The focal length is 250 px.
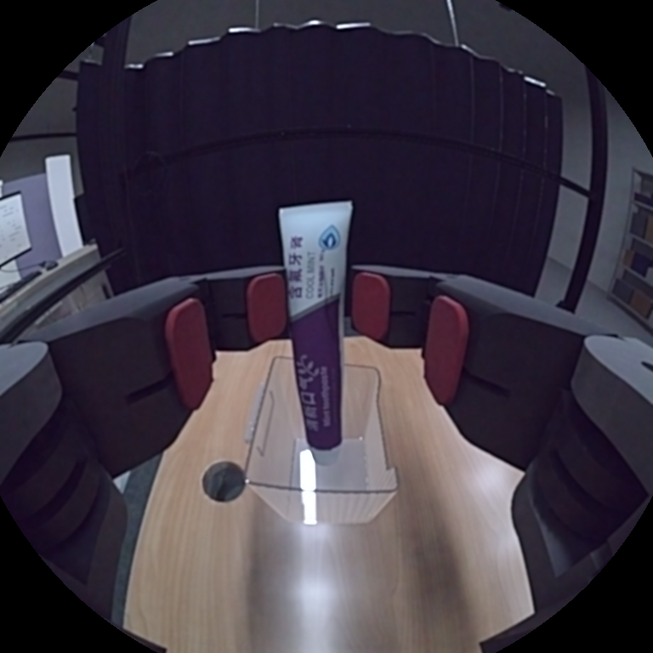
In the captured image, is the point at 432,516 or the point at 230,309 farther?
the point at 432,516

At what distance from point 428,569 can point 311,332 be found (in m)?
0.223

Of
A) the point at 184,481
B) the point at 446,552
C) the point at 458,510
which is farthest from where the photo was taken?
the point at 184,481

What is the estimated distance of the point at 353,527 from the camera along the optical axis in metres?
0.174

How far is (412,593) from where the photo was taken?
11.3 cm

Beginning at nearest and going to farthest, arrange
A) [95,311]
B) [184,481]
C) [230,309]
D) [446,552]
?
[95,311] → [230,309] → [446,552] → [184,481]

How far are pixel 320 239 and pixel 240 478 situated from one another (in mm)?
287

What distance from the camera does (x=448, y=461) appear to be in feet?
0.728

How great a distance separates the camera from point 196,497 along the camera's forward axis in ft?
0.625

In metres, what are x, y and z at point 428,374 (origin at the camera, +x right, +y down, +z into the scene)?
(0.038, 0.018, 0.087)

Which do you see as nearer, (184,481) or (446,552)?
(446,552)

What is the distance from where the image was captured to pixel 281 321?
0.141 metres

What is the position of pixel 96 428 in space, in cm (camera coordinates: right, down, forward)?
(-5.6, 2.5, 4.0)

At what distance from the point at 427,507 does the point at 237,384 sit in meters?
0.279

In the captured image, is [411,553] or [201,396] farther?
[411,553]

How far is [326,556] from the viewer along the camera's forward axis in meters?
0.151

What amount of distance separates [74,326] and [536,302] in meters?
0.130

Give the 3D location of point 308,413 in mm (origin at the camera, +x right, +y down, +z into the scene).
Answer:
(-13, 62, 172)

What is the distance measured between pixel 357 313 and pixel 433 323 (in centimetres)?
6.2

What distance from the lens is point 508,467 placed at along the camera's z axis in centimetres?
19.9

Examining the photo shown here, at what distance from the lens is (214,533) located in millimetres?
161

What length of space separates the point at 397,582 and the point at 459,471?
0.427ft

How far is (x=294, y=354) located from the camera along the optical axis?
0.162 metres
